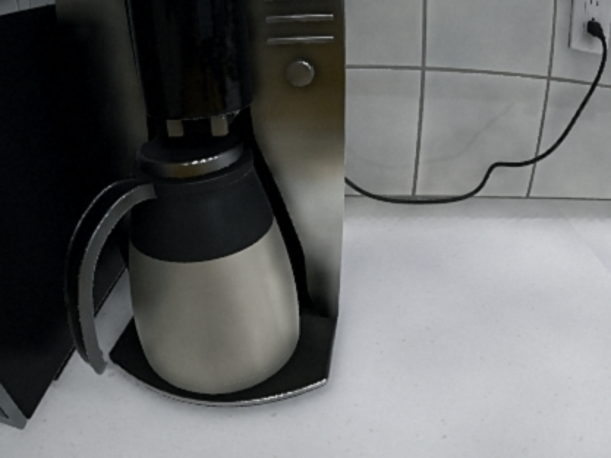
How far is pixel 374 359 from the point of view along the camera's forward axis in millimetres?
384

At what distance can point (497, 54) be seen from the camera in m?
0.52

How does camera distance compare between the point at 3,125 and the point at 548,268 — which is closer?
the point at 3,125

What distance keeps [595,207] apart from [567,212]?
7.7 centimetres

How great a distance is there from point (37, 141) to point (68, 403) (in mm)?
239

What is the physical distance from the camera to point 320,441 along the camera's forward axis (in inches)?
12.23

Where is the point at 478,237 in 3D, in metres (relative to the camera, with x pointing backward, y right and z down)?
(-0.552, 0.238, 0.013)

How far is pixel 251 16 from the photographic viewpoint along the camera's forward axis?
0.25 meters

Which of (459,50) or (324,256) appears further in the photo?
(459,50)

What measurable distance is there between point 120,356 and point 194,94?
26.3cm

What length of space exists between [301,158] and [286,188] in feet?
0.09

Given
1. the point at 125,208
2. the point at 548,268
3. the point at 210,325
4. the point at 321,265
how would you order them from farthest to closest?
the point at 548,268 → the point at 321,265 → the point at 210,325 → the point at 125,208

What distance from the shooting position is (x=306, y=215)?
1.100 ft

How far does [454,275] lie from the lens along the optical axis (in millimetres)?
485

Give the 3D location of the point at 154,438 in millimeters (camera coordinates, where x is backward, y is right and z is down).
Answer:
(-306, -121, 175)

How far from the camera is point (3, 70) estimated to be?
24.6 cm

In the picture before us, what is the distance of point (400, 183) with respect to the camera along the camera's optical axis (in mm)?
639

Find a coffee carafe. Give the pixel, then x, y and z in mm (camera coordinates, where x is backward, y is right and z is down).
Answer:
(186, 212), at (-271, -78, -10)
